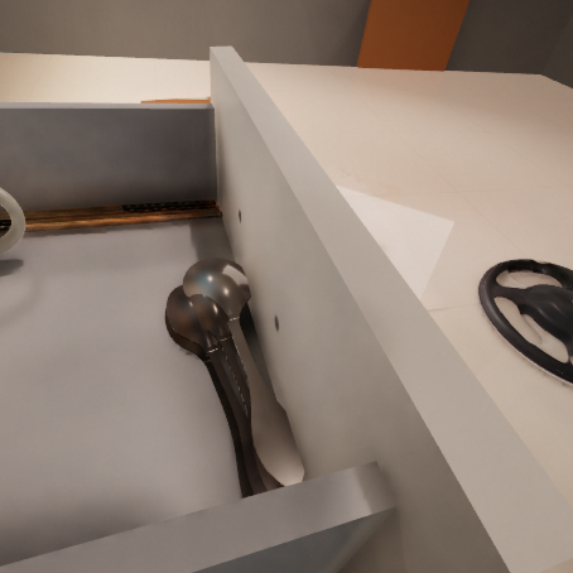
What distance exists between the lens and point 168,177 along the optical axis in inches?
13.36

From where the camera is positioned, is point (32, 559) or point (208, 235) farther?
point (208, 235)

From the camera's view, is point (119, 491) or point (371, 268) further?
point (119, 491)

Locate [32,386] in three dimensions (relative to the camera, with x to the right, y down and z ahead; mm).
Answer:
(-142, 56, 217)

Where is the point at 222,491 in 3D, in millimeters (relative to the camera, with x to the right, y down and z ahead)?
(-31, 98, 188)

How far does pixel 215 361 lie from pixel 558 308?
1245 mm

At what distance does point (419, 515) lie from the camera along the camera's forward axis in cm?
9.4

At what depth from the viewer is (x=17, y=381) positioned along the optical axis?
0.218 m

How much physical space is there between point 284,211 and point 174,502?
0.473 feet

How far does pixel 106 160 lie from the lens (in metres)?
0.314

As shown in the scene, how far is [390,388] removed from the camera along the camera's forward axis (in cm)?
10.0

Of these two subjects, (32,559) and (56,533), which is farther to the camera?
(56,533)

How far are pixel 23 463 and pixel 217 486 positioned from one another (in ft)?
0.309

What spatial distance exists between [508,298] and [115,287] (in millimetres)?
1274

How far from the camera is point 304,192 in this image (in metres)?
0.155

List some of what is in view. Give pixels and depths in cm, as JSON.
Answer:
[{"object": "wooden chopsticks", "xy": [139, 213], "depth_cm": 33.5}, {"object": "steel spoon", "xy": [179, 304], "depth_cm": 25.5}]

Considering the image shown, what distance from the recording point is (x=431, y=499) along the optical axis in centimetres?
8.9

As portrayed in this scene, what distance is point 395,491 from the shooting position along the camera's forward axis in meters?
0.104
